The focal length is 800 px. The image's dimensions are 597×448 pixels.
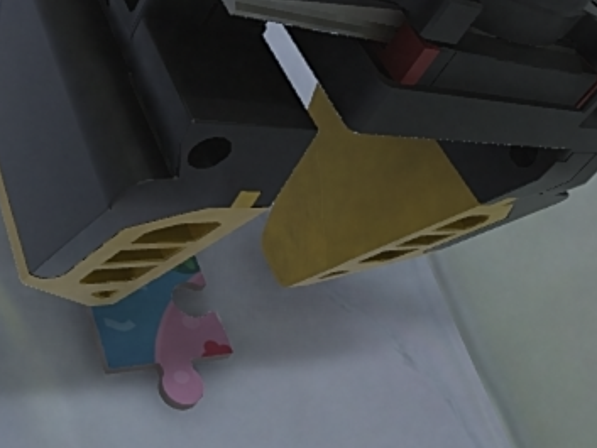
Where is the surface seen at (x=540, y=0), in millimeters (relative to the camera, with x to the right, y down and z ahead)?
(33, -31, 107)

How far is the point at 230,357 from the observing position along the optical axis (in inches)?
7.45

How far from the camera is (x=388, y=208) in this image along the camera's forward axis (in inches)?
6.57

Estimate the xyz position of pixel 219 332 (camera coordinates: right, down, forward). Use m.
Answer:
(-0.018, 0.024, 0.188)

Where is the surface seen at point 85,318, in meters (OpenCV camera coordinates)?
(-0.045, 0.020, 0.176)

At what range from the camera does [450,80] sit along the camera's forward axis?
4.15 inches

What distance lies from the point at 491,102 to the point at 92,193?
2.20 inches

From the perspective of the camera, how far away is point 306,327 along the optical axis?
20.8 cm

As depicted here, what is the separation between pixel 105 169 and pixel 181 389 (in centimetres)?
8.1

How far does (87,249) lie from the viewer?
0.392ft

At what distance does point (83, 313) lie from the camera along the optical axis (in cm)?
17.7

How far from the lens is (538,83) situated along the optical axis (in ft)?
0.380

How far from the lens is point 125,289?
153 mm

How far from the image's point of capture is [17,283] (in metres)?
0.174

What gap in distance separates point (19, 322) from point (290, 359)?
6.3 centimetres
